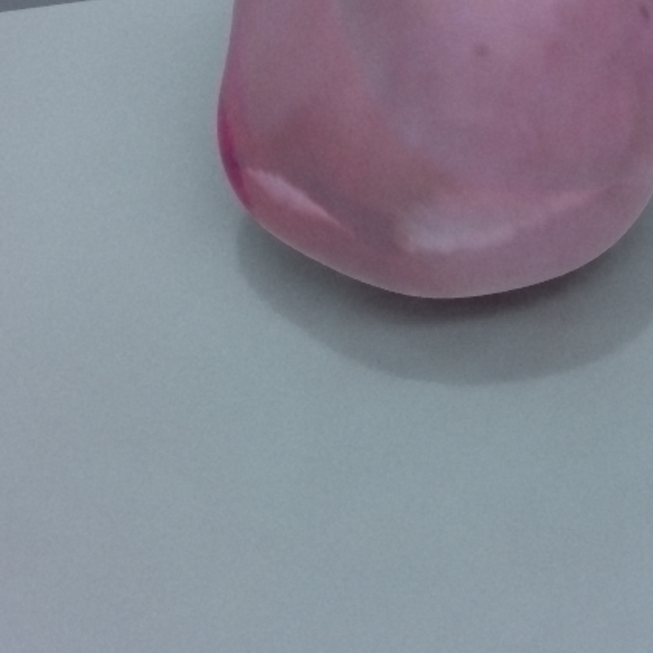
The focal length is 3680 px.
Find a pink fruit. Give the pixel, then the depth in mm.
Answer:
(537, 41), 462 mm

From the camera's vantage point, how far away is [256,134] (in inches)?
19.01

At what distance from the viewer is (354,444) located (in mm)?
483

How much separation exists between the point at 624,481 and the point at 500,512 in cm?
1.7

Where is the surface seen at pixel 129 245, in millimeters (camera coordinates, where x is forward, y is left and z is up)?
(516, 28, 11)

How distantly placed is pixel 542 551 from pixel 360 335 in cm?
4.9

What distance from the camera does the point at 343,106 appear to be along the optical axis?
0.467m

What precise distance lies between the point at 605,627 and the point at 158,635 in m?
0.056

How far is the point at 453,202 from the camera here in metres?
0.466

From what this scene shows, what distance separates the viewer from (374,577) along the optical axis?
465 mm

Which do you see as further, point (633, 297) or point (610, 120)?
point (633, 297)

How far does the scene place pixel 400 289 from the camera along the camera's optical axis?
48.6 centimetres

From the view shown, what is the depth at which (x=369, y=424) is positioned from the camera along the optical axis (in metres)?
0.486

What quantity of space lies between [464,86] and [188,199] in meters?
0.073

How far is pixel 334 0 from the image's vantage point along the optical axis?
469 mm

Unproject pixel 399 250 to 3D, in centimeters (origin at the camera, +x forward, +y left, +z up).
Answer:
(47.4, -0.9, 1.0)
